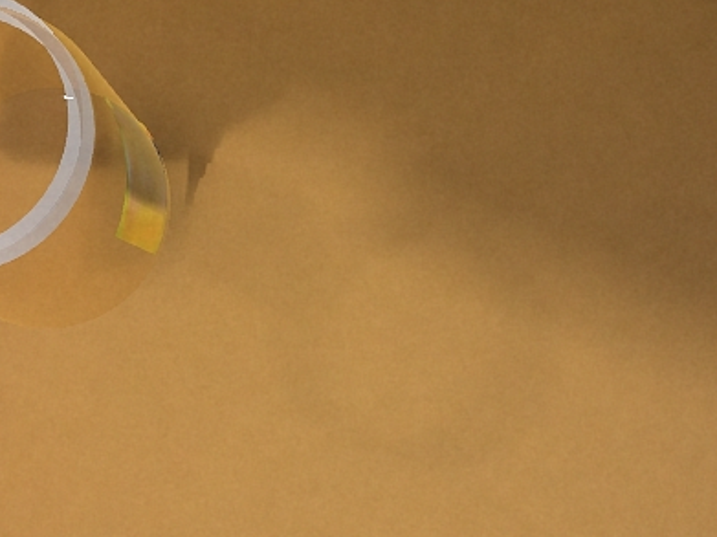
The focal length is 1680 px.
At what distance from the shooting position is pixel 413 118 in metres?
0.29

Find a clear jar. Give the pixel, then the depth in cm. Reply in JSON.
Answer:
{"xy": [74, 180], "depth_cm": 22.7}

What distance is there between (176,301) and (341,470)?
0.04 m

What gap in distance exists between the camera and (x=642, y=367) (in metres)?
0.28

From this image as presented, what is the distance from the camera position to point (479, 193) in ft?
0.93

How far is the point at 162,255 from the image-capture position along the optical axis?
0.28m

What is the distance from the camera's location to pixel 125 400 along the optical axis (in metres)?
0.28

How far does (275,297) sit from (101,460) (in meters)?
0.04

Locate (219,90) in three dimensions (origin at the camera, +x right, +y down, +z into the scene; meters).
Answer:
(-0.024, -0.030, 0.289)

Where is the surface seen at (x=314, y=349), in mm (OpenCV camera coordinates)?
(-7, 13, 281)

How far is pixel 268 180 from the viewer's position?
286 mm

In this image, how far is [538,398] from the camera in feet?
0.91

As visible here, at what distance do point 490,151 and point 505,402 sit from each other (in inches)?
1.66

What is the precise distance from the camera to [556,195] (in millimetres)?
283

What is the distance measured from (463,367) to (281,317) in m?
0.03
